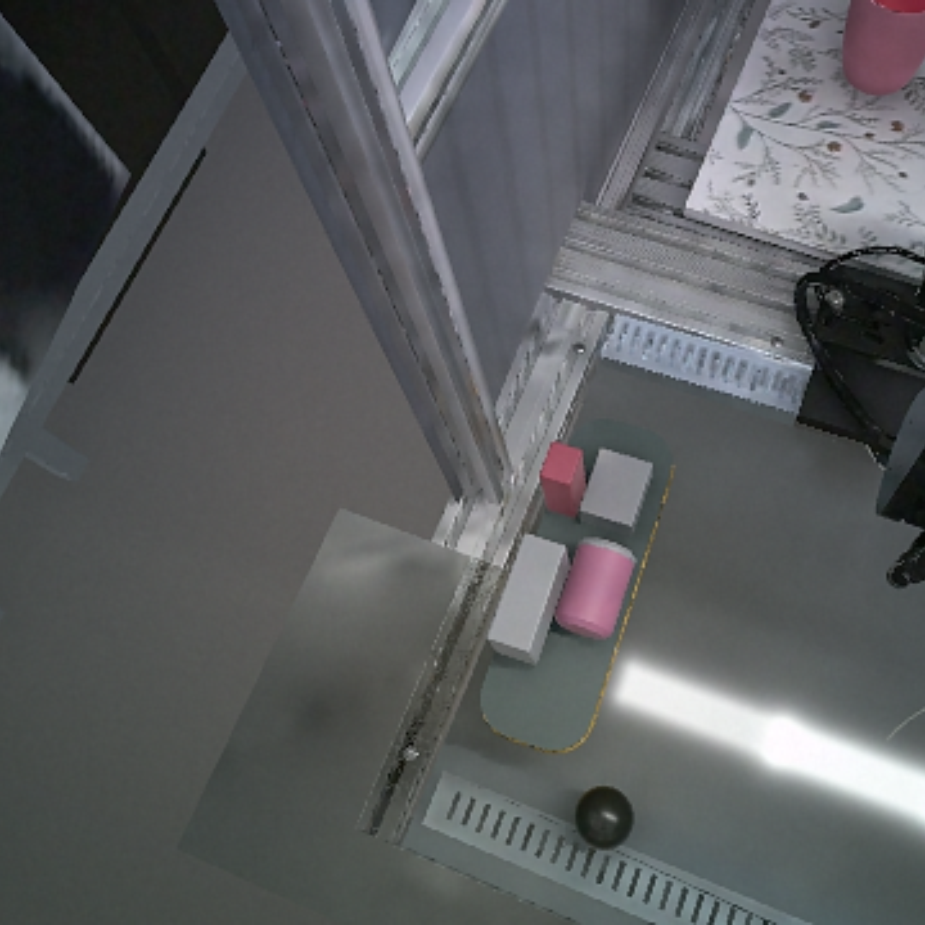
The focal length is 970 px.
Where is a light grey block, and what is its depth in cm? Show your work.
Pixel: (538, 581)
Edges: (509, 657), (549, 540)
Span in the image = √((549 - 509)² + (657 - 540)²) = 124 px
Real span ≈ 8.1 cm
Distance from the camera = focal length · real span / span in the image = 970 · 8.1 / 124 = 63.4 cm
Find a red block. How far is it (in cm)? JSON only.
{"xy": [563, 499], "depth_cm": 63.1}
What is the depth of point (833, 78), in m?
0.85
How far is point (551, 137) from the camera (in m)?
0.69
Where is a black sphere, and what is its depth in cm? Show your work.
Pixel: (597, 815)
Edges: (603, 786), (603, 850)
Span in the image = 850 - 786 = 64 px
Real span ≈ 3.9 cm
Distance from the camera = focal length · real span / span in the image = 970 · 3.9 / 64 = 59.1 cm
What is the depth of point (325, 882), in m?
0.65
